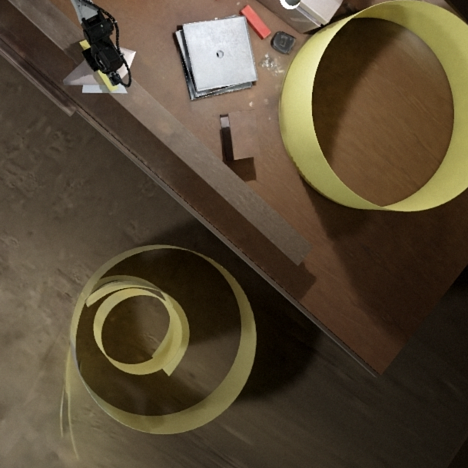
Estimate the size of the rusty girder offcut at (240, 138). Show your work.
Real size ~ 16.5 cm
Edges: (237, 111), (243, 158)
Size in the image = sqrt((243 - 237)**2 + (158 - 111)**2) = 47 px
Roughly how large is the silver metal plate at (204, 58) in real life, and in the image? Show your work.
Real size ~ 23.1 cm
Edges: (213, 20), (226, 85)
Size in the image = sqrt((226 - 213)**2 + (85 - 20)**2) = 66 px
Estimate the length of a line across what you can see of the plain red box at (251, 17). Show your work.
Real size ~ 12.5 cm
Edges: (243, 8), (266, 36)
Size in the image = sqrt((266 - 243)**2 + (36 - 8)**2) = 36 px
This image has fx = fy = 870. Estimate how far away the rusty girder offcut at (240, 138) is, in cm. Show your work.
Depth = focal length * real size / size in the image = 870 * 16.5 / 47 = 305.4 cm
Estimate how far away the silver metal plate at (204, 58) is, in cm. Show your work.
Depth = focal length * real size / size in the image = 870 * 23.1 / 66 = 304.5 cm
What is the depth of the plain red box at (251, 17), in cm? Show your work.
Depth = focal length * real size / size in the image = 870 * 12.5 / 36 = 302.1 cm
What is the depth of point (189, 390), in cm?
389.9
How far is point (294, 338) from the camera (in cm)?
403.5
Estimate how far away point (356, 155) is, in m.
3.316
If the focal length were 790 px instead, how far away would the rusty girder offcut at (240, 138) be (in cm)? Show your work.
Depth = focal length * real size / size in the image = 790 * 16.5 / 47 = 277.3 cm
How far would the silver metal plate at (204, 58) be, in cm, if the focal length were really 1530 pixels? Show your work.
Depth = focal length * real size / size in the image = 1530 * 23.1 / 66 = 535.5 cm
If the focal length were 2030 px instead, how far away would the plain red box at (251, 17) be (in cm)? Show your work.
Depth = focal length * real size / size in the image = 2030 * 12.5 / 36 = 704.9 cm
